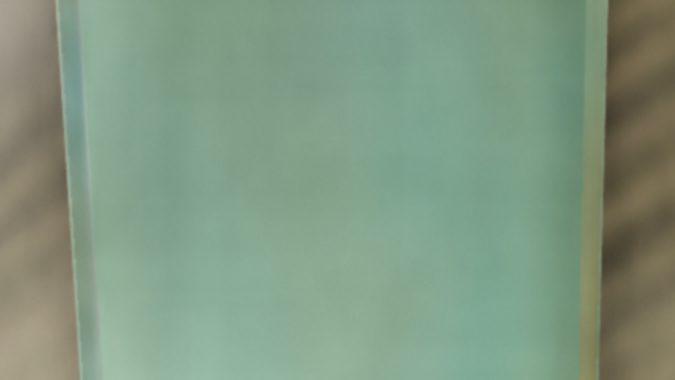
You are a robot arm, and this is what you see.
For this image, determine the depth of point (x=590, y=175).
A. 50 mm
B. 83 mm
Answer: B.
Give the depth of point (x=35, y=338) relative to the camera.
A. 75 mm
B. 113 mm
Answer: B.
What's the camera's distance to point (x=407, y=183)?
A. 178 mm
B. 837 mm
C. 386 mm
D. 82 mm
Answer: D.
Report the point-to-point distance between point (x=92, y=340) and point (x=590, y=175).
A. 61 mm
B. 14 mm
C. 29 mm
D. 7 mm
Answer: C.
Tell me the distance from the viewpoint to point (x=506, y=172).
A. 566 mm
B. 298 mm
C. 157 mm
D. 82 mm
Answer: D.
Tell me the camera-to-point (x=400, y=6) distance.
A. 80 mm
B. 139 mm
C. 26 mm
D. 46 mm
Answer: A.
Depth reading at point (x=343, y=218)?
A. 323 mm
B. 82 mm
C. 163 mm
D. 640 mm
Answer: B.
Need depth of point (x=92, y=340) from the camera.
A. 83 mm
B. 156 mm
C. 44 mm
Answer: A.
